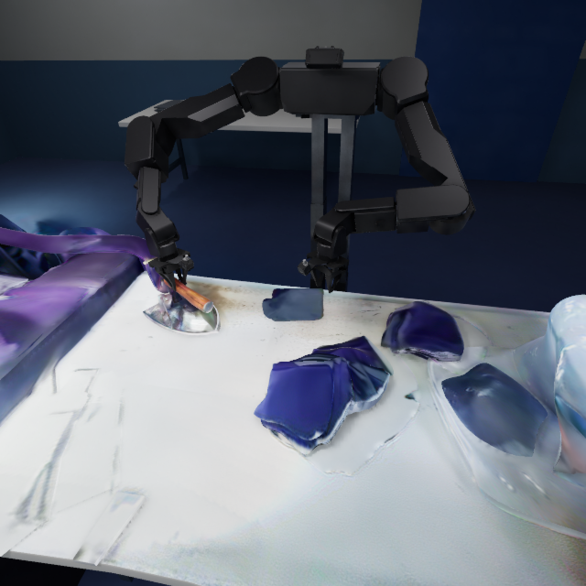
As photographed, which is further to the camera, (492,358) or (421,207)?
(492,358)

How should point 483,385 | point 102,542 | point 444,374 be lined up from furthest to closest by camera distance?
point 444,374
point 483,385
point 102,542

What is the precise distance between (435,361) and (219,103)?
3.012 ft

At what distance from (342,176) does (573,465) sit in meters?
0.995

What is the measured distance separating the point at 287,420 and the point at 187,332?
0.430 metres

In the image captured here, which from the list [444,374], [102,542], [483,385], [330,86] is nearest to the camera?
[102,542]

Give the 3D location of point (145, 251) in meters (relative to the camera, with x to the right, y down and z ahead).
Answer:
(-0.435, -0.122, 1.184)

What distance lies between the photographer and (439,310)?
1.163 meters

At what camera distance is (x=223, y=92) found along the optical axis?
114.2 centimetres

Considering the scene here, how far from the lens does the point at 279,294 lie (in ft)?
4.290

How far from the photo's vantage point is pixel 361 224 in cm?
103.8

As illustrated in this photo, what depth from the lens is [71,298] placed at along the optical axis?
1.153m

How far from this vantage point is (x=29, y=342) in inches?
40.13

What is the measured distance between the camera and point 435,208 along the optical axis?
950mm

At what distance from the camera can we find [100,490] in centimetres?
79.9

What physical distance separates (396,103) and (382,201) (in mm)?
266

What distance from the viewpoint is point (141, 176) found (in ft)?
3.608

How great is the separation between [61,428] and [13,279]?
29.92 inches

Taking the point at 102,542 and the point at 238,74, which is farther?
the point at 238,74

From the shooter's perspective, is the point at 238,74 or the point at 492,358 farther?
the point at 238,74

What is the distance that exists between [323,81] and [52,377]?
105.5 centimetres

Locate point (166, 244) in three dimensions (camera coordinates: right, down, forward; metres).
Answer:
(-0.341, -0.129, 1.083)

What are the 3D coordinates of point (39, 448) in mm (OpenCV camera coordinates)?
(-552, 338, 877)
